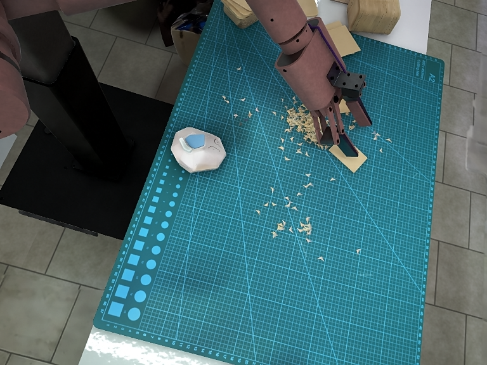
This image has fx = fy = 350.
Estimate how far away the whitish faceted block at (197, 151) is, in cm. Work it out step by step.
Actual size ≈ 8.1 cm
Edge pixels: (172, 143), (223, 160)
Size in the image = √((223 - 172)² + (160 - 143)²) = 54 px
Distance = focal length × actual size / size in the image = 350 × 8.1 / 54 = 52.5 cm
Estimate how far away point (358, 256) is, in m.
0.541
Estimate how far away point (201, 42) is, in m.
0.632
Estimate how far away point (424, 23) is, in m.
0.711
